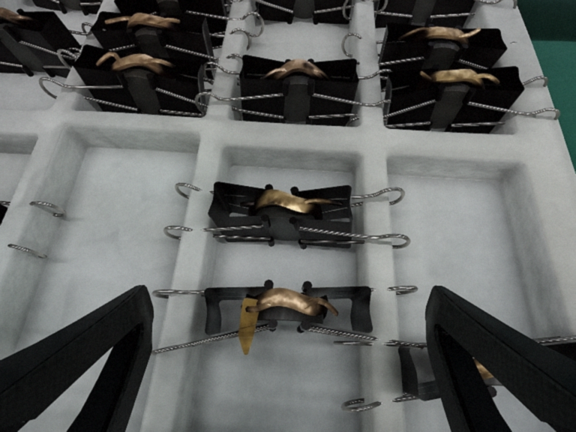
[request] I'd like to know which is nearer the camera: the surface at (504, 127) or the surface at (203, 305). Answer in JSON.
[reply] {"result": "surface at (203, 305)"}
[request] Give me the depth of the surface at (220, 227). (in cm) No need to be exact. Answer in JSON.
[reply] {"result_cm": 17}
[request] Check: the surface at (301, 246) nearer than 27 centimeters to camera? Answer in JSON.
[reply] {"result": true}
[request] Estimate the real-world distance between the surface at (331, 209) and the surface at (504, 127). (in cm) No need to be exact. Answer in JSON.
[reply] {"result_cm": 13}
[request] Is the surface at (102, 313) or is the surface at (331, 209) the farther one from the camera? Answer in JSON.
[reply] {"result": "surface at (331, 209)"}
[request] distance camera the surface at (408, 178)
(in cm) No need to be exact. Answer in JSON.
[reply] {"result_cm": 21}
